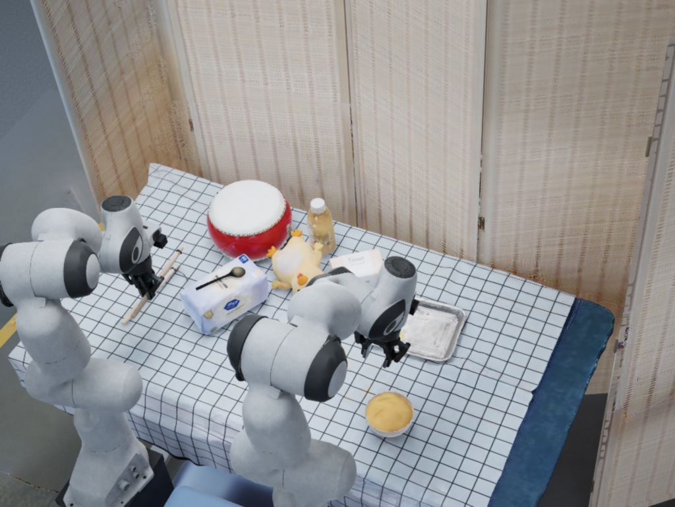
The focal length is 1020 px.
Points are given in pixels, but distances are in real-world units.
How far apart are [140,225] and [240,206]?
1.552ft

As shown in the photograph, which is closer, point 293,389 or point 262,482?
point 293,389

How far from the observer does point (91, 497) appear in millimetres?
2314

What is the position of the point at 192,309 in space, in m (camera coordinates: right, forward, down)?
(-0.376, 2.653, 0.144)

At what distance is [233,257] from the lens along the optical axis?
2836 millimetres

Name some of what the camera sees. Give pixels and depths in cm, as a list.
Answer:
- tissue pack (219, 300): 264.4 cm
- yellow plush toy (287, 263): 270.9 cm
- red drum (234, 229): 277.3 cm

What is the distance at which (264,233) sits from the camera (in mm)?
2784

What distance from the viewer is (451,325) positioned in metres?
2.662

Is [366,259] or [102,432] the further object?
[366,259]

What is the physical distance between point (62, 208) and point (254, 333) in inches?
20.97

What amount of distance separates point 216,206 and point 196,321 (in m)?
0.348

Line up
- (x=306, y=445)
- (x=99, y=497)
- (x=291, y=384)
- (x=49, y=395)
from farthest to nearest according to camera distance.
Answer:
(x=99, y=497) > (x=49, y=395) > (x=306, y=445) > (x=291, y=384)

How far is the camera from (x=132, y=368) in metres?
2.161

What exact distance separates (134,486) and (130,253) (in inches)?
21.44

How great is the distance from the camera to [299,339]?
5.744 ft

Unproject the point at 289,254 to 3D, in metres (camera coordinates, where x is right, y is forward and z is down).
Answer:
(-0.128, 2.714, 0.003)

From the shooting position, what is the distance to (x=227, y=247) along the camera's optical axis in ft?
9.214

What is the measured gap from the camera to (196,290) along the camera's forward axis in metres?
2.668
